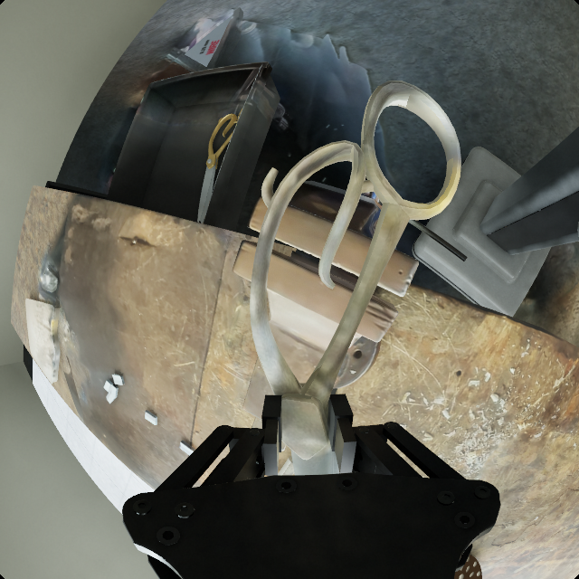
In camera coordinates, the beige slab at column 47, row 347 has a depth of twenty-two inches.
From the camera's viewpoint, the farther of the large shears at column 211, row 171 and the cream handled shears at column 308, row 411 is the large shears.
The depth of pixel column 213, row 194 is seventeen inches.
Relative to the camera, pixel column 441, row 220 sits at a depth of thirty-six inches.
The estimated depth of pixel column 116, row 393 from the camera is eighteen inches.
